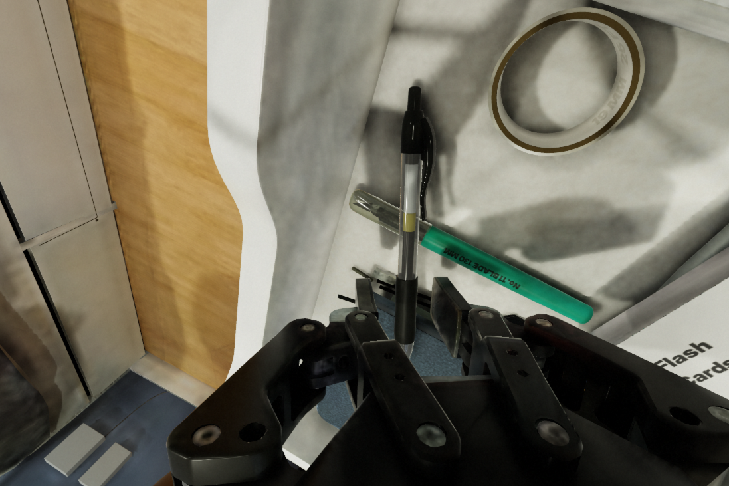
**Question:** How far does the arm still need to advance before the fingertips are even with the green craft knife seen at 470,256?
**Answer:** about 0.5 centimeters

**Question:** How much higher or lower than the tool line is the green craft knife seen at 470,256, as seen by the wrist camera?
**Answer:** 1.7 centimeters up

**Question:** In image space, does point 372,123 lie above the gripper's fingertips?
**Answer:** yes

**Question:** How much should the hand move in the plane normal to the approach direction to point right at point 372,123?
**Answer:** 1.1 centimeters left / 8.0 centimeters up

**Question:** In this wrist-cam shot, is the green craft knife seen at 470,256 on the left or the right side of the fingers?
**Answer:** right

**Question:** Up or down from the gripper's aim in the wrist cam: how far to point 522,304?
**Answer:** 1.2 centimeters down

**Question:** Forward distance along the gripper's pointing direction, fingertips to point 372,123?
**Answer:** about 2.6 centimeters

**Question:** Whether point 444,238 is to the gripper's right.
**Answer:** yes

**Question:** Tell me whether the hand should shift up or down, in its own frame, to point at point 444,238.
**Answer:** up

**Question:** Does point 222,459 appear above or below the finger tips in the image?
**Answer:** below

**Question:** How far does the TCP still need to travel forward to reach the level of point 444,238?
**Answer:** about 1.1 centimeters

